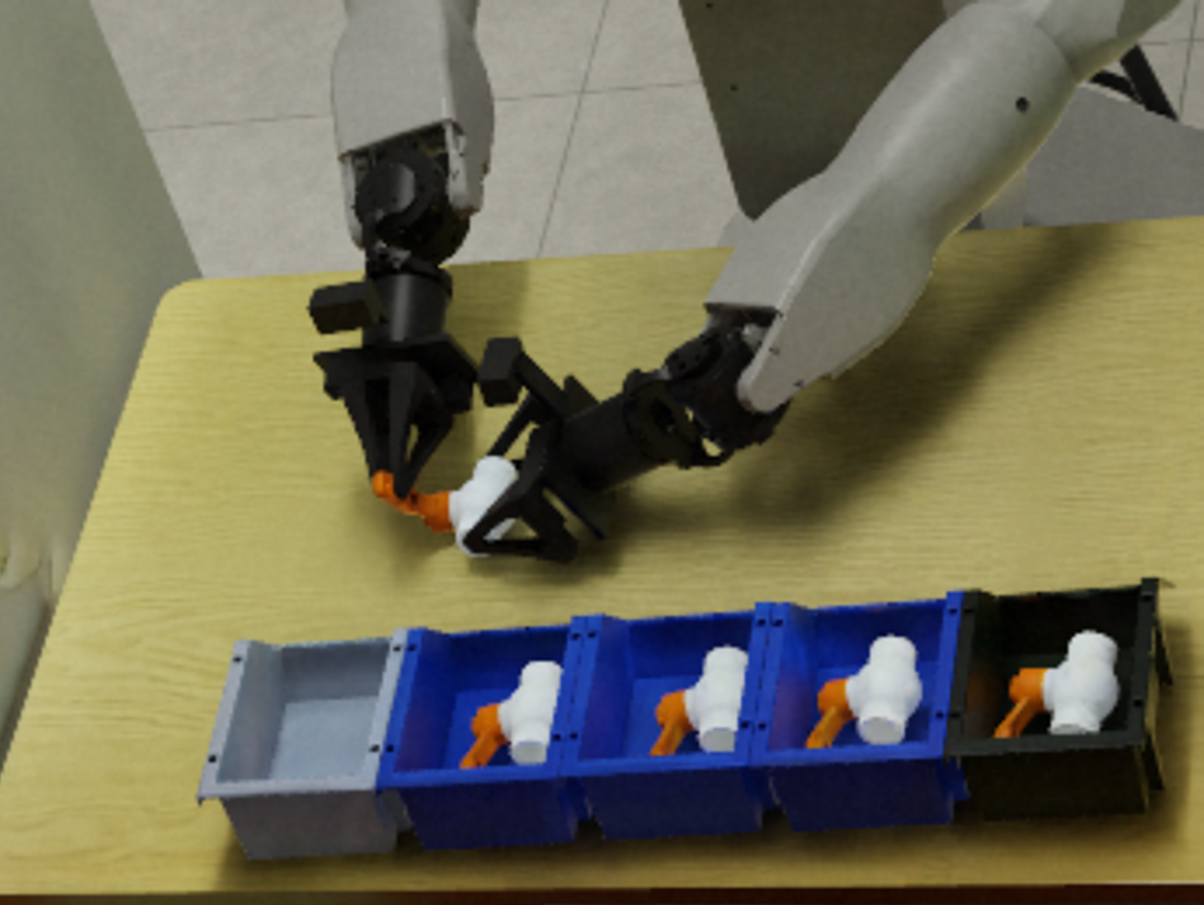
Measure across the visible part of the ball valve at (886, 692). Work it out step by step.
Actual size ~ 6.5 cm
Edge pixels: (821, 692), (922, 692)
Apparent size = 922 - 821 = 101 px
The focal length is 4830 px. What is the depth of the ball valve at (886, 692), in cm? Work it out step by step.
Depth = focal length * actual size / apparent size = 4830 * 6.5 / 101 = 310.8 cm
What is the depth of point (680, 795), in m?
3.064
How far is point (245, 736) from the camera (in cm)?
320.9
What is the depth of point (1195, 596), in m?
3.091
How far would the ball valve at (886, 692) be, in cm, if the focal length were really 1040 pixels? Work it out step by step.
Depth = focal length * actual size / apparent size = 1040 * 6.5 / 101 = 66.9 cm
